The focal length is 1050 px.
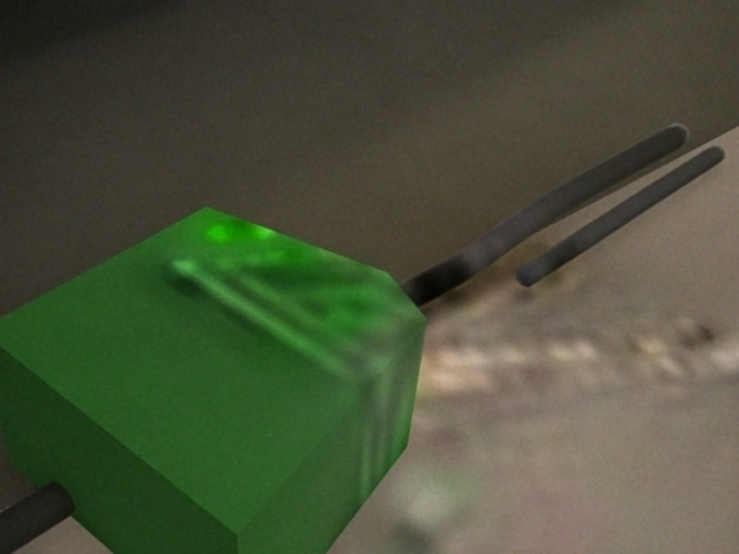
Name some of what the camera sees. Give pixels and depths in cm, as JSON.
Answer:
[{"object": "green block", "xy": [150, 399], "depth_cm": 18.6}]

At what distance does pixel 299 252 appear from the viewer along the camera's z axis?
0.728ft

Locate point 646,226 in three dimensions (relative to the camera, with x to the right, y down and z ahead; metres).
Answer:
(0.079, -0.014, 0.302)

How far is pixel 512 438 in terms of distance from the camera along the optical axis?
236 mm

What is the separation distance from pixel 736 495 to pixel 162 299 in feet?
0.422

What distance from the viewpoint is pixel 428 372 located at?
0.821ft

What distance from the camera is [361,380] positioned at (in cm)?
19.3

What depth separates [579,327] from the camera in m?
0.266

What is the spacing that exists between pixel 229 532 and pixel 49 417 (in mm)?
49

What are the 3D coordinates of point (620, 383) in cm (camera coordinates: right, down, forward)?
(6.0, 2.5, 25.2)

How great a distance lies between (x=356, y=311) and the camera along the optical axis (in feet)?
0.683

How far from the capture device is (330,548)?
0.687 feet

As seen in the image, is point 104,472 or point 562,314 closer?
point 104,472

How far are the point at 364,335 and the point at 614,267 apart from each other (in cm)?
10.9

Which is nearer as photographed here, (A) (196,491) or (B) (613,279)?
(A) (196,491)

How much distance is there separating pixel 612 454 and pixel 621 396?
0.019 metres

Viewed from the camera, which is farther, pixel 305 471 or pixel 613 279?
pixel 613 279

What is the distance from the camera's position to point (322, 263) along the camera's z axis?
0.219 metres
